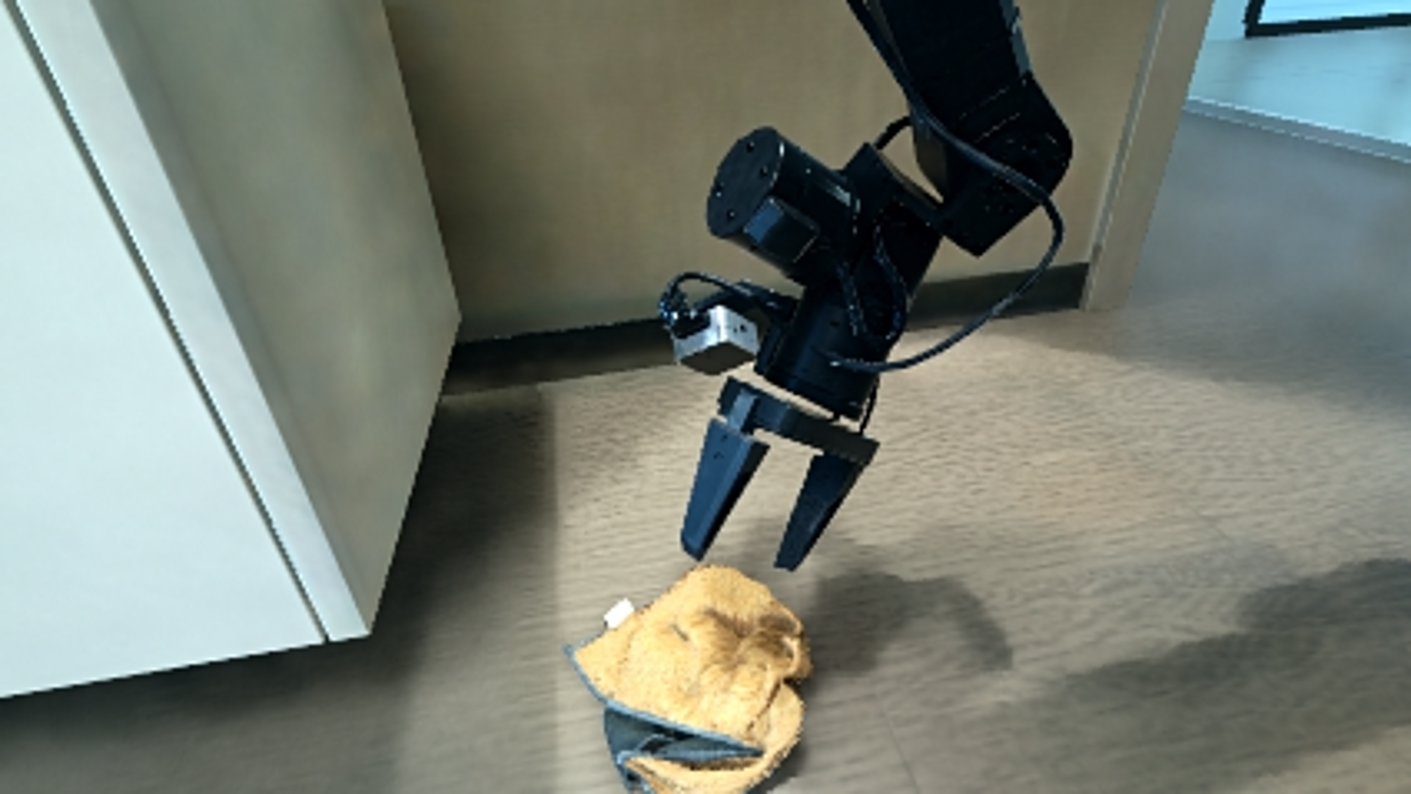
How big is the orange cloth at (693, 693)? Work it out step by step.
True span ≈ 12.8 cm
Edges: (607, 735), (806, 640)
Span in the image = √((806 - 607)² + (735 - 640)²) = 221 px
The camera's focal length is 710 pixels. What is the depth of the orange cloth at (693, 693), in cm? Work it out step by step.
Distance from the camera = focal length · true span / span in the image = 710 · 12.8 / 221 = 41.1 cm
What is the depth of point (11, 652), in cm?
30.7
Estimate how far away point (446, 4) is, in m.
0.556
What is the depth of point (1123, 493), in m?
0.560
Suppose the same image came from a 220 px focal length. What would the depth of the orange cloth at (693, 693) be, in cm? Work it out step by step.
Distance from the camera = focal length · true span / span in the image = 220 · 12.8 / 221 = 12.7 cm
